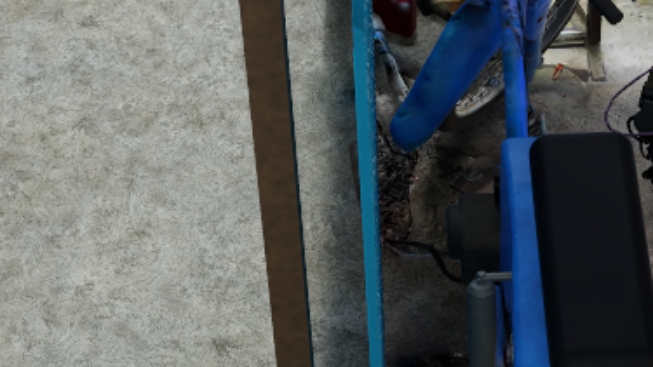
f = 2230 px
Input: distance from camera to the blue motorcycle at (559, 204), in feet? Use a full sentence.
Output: The blue motorcycle at (559, 204) is at a depth of 13.4 ft.
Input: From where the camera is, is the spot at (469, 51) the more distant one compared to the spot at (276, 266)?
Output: Yep.
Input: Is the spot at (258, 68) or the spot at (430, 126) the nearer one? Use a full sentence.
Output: Out of the spot at (258, 68) and the spot at (430, 126), closest to the camera is the spot at (258, 68).
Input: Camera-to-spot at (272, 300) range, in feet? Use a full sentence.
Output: From the viewpoint of this photo, the spot at (272, 300) is 12.2 ft away.
